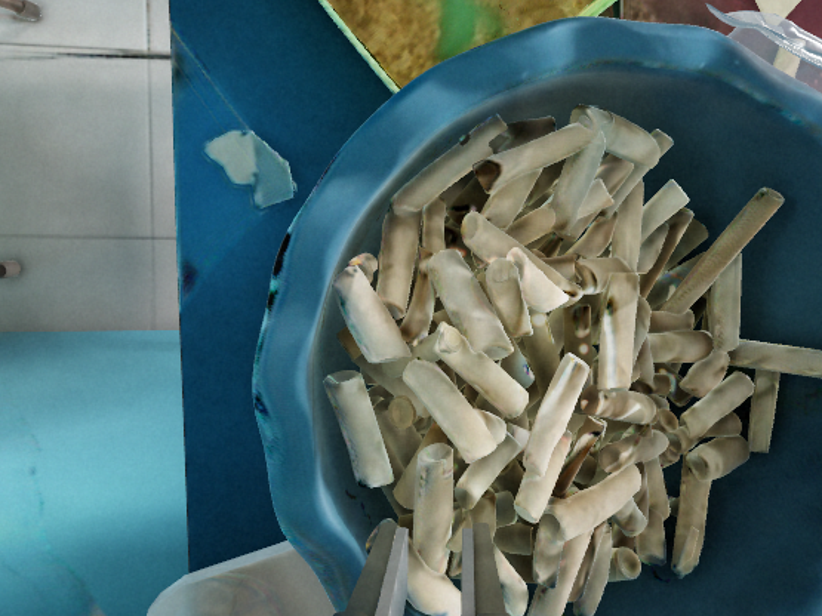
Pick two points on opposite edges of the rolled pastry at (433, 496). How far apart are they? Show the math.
Real size ~ 4.4 cm
Endpoints: (430, 568), (436, 442)
Size in the image = sqrt((436 - 430)**2 + (568 - 442)**2) = 126 px
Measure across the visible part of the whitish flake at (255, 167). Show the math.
Real size ~ 3.9 cm
Endpoints: (224, 134), (285, 199)
Size in the image = sqrt((285 - 224)**2 + (199 - 134)**2) = 89 px
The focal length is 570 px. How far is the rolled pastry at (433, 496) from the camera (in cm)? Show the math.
Distance = focal length * real size / size in the image = 570 * 4.4 / 126 = 19.9 cm
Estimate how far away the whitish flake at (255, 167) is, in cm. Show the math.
Distance = focal length * real size / size in the image = 570 * 3.9 / 89 = 25.0 cm
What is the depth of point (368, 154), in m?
0.172
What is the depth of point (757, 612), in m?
0.216
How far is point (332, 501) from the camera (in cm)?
18.6
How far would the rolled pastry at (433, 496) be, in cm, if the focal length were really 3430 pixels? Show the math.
Distance = focal length * real size / size in the image = 3430 * 4.4 / 126 = 119.8 cm
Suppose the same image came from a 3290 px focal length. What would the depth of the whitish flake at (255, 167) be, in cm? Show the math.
Distance = focal length * real size / size in the image = 3290 * 3.9 / 89 = 144.2 cm
